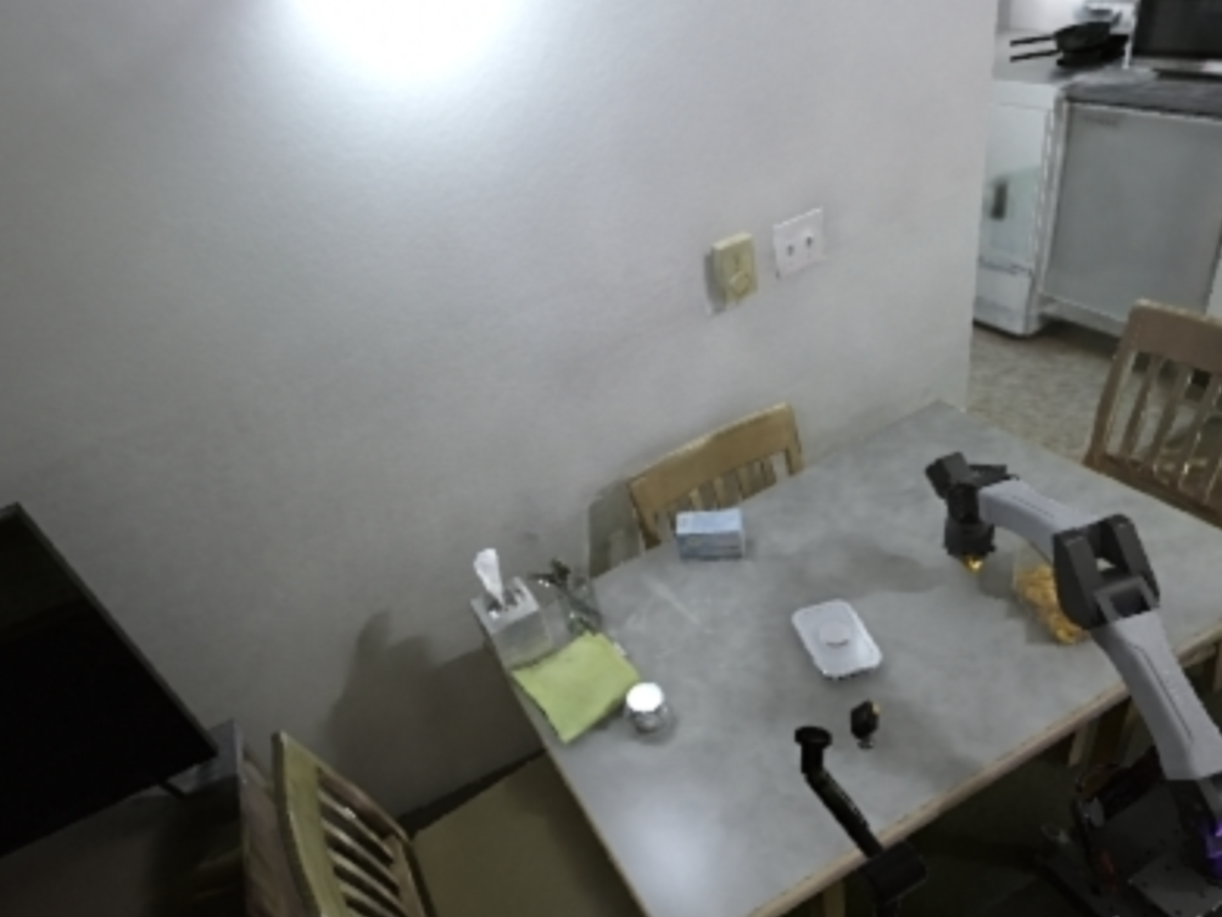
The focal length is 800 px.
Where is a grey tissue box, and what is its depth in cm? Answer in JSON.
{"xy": [525, 647], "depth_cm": 155.3}
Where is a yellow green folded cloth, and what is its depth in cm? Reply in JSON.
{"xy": [590, 678], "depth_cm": 148.5}
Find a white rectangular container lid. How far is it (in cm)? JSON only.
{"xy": [833, 625], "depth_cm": 141.4}
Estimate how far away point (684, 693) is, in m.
1.436
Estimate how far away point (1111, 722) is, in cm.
141.9
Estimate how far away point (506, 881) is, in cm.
157.9
